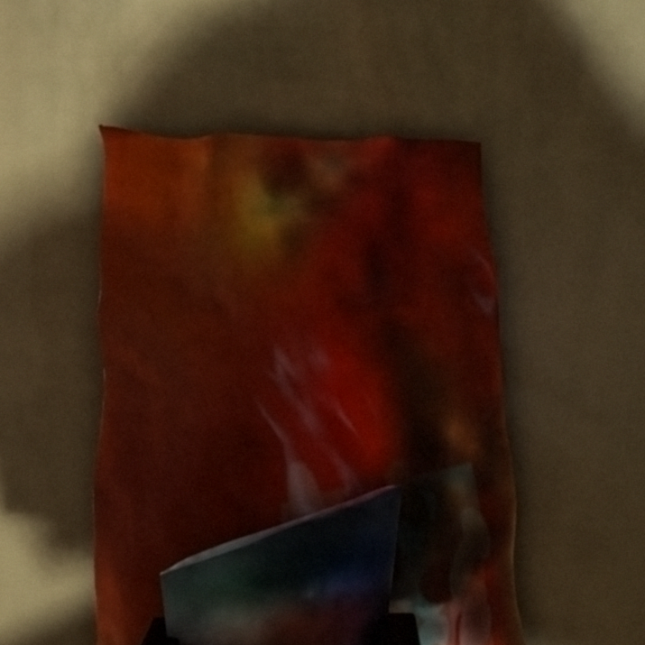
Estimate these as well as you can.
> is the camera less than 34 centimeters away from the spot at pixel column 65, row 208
yep
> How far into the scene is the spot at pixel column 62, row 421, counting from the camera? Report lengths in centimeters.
Estimated at 18.2 centimeters.
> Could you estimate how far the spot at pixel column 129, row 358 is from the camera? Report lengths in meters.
I'd estimate 0.150 meters.
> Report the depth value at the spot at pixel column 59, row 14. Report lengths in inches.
It's roughly 6.7 inches from the lens.
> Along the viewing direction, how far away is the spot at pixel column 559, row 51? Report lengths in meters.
I'd estimate 0.154 meters.
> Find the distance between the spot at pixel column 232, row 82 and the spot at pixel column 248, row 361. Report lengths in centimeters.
Somewhere around 8.3 centimeters.
